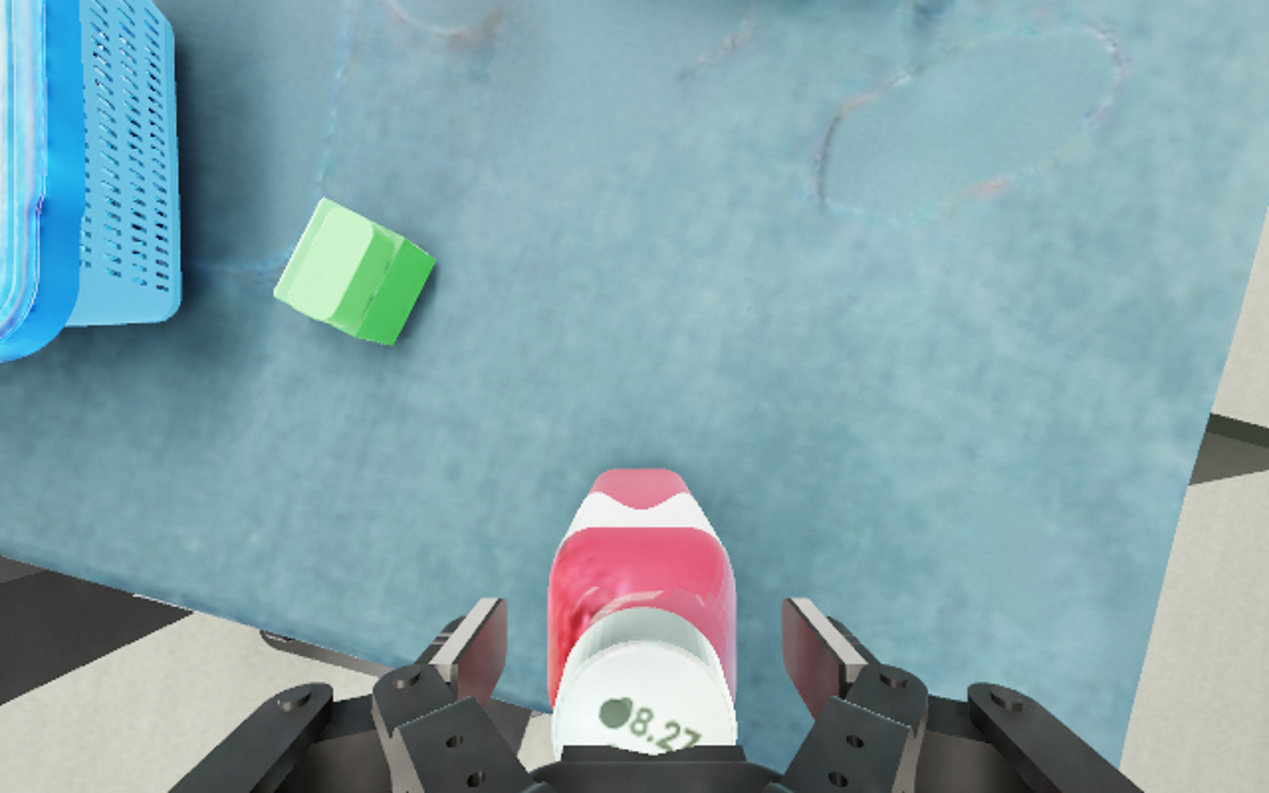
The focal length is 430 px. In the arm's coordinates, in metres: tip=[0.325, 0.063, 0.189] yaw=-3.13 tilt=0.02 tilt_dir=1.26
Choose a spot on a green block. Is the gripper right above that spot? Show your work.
Green block: pixel (346, 290)
Where the gripper would land: (640, 512)
Error right in the picture ~ -0.152 m
Error up in the picture ~ 0.128 m
Picture right, in the arm's axes = (cos(yaw), sin(yaw)) = (cos(-3.13), sin(-3.13)) = (-1.000, -0.012)
Picture up, in the arm's axes = (-sin(yaw), cos(yaw)) = (0.012, -1.000)
Move = error right * picture right + error up * picture up = -0.152 * (-1.000, -0.012) + 0.128 * (0.012, -1.000) = (0.154, -0.126) m
Target = tip + move = (0.325, 0.063) + (0.154, -0.126) = (0.479, -0.063) m
Distance to move = sqrt(0.154**2 + (-0.126)**2) = 0.199 m
Lined up (within 0.02 m)? 0.199 >= 0.02, so no
